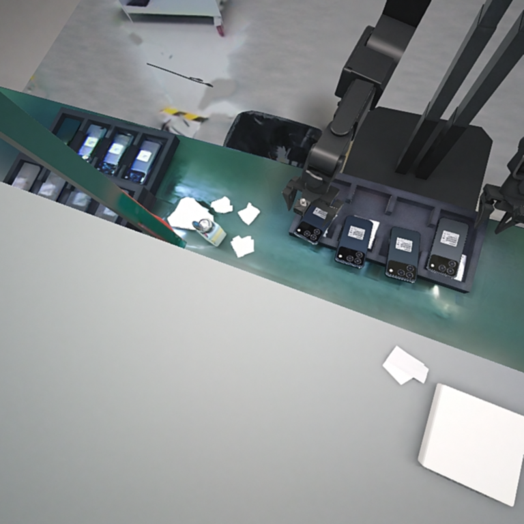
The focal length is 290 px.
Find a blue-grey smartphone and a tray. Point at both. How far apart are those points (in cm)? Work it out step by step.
Blue-grey smartphone: at (349, 237), depth: about 80.4 cm
Tray: at (125, 127), depth: about 101.3 cm
Gap across the image: about 81.7 cm
Depth gap = 101.3 - 80.4 = 20.9 cm
Straight-line distance = sqrt(gap across the image^2 + depth gap^2) = sqrt(81.7^2 + 20.9^2) = 84.3 cm
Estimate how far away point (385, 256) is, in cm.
80.6
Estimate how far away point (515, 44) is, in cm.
74.1
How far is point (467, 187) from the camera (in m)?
1.318
